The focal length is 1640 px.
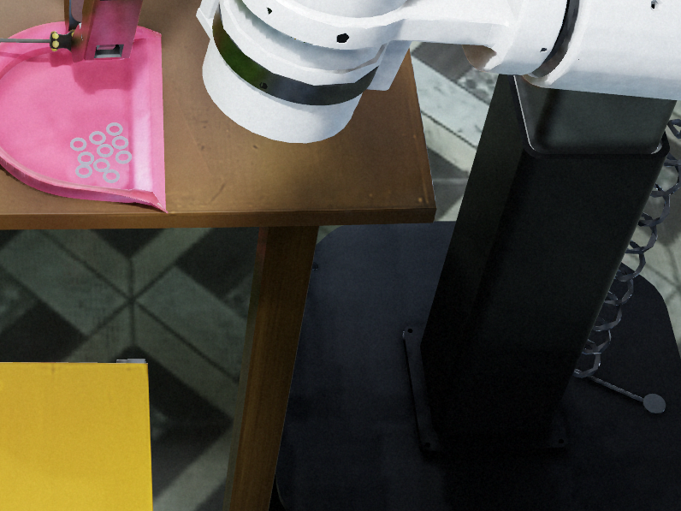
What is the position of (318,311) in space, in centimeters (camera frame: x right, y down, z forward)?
(-2.7, 7.0, 204.2)

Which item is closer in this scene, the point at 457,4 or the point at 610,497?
the point at 457,4

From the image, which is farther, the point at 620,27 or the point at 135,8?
the point at 135,8

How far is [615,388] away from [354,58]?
1.28 metres

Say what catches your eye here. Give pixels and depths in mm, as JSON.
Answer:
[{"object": "screwdriver", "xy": [63, 40], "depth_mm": 1280}, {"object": "pink dustpan", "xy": [2, 100], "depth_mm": 1300}]

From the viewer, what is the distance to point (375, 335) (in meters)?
2.03

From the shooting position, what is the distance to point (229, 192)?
1.27 meters

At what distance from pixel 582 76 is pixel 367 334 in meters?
1.21

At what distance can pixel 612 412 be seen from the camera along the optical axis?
2006 millimetres

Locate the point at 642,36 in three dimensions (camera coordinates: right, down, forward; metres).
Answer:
(0.152, -0.110, 0.830)

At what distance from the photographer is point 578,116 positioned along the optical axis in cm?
150.8

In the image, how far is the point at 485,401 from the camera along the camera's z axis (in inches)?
74.13

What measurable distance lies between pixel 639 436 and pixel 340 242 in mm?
446

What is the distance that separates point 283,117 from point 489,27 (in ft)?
0.37

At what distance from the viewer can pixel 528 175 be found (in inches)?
61.39

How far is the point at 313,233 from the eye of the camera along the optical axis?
141.3cm

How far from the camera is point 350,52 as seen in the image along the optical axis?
0.81 metres
